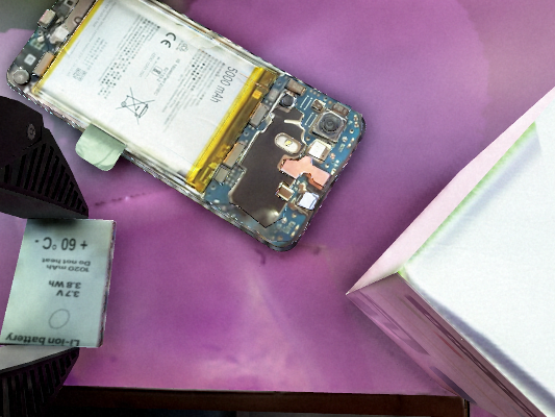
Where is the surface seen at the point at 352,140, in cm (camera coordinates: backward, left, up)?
(-22.9, -3.4, 3.1)

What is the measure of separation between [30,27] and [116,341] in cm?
16.2

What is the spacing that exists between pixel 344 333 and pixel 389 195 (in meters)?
0.066

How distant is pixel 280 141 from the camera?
0.746 ft

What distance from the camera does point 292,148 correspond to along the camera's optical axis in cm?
22.7

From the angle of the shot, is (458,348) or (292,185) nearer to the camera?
(458,348)

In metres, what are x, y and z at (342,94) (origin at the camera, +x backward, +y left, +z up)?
(-0.239, -0.031, 0.055)

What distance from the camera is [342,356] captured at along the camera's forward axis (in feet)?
0.723

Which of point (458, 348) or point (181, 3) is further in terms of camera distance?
point (181, 3)

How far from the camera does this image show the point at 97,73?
233mm

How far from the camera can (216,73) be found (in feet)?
0.763

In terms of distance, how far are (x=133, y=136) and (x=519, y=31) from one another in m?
0.190

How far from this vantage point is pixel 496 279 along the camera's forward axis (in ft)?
0.372

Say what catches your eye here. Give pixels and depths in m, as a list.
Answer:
- phone battery [60, 315]: 0.189 m

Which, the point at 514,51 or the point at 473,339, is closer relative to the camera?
the point at 473,339

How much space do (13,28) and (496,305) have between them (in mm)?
253

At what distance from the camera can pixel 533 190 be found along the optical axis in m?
0.117

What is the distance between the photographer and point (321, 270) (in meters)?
0.226
